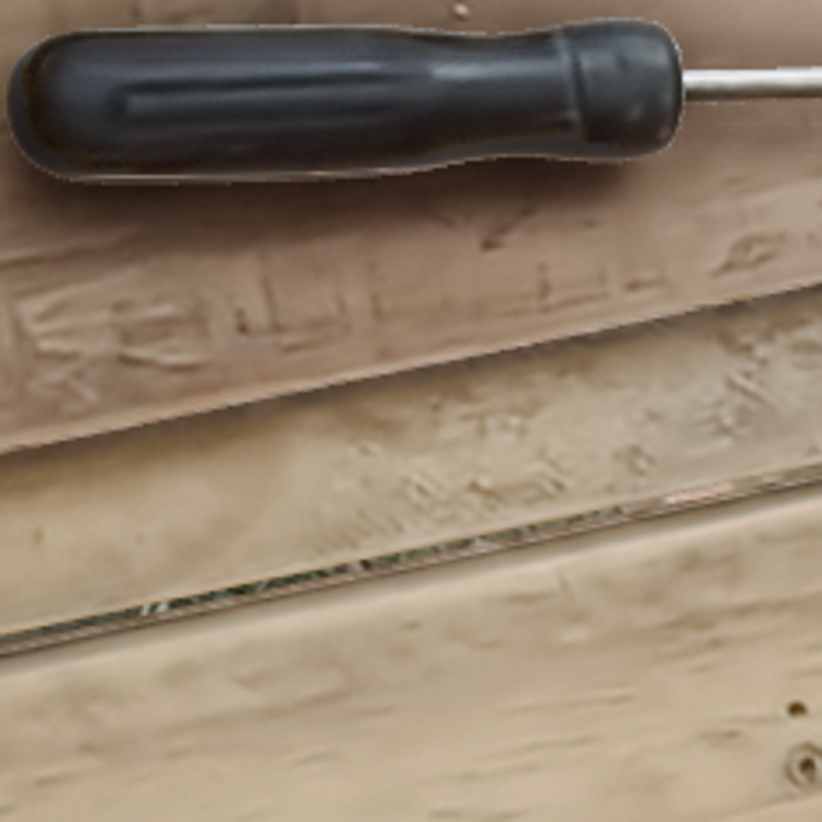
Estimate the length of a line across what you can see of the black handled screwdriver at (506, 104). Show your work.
Actual span ≈ 1.6 cm
Endpoints: (505, 31), (508, 156)
Span in the image = sqrt((508 - 505)^2 + (156 - 31)^2) = 125 px
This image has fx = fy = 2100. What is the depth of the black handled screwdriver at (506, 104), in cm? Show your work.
Depth = focal length * actual span / span in the image = 2100 * 1.6 / 125 = 26.9 cm
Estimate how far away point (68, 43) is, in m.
0.27
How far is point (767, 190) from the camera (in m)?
0.30
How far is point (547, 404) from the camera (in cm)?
31.4
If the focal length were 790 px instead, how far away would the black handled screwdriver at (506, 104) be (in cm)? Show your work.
Depth = focal length * actual span / span in the image = 790 * 1.6 / 125 = 10.1 cm
